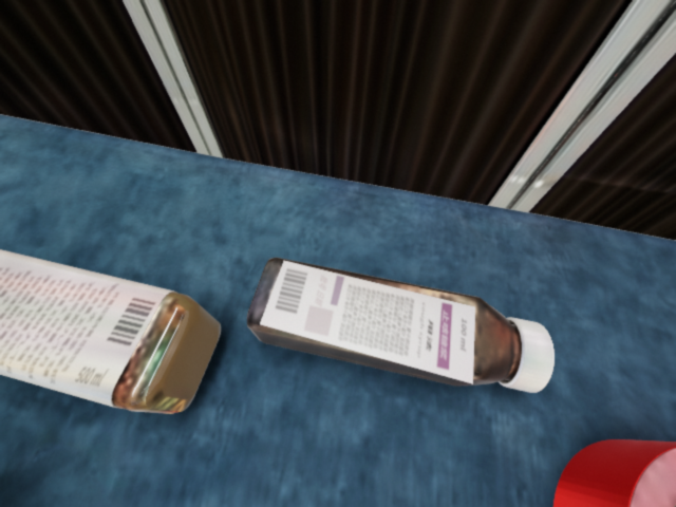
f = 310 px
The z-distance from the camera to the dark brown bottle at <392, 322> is 0.159 m.
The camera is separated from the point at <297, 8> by 0.312 m.
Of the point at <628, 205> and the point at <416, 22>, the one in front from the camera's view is the point at <416, 22>.
